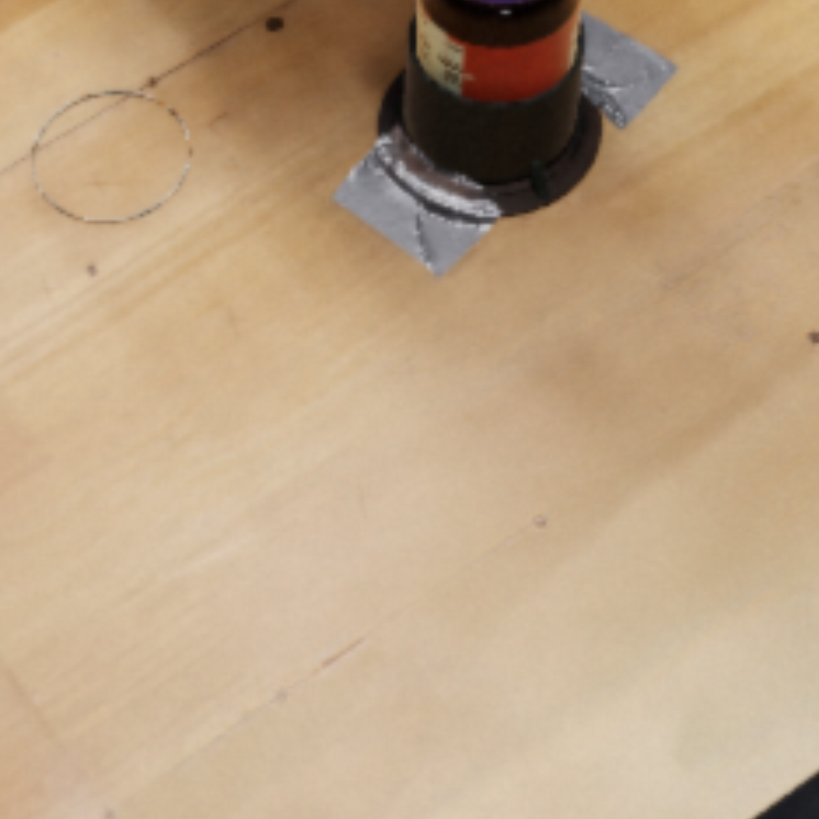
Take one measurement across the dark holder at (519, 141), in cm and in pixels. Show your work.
Actual size ≈ 10.6 cm
Opposite edges: (378, 112), (601, 121)
Apparent size = √((601 - 378)² + (121 - 112)²) = 223 px
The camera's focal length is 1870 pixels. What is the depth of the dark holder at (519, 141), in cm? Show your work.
Distance = focal length · actual size / apparent size = 1870 · 10.6 / 223 = 88.9 cm
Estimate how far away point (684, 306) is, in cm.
84.5
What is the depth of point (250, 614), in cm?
79.7
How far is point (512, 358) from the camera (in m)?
0.84
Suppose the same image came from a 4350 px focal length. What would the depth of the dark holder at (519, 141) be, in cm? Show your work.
Distance = focal length · actual size / apparent size = 4350 · 10.6 / 223 = 206.8 cm
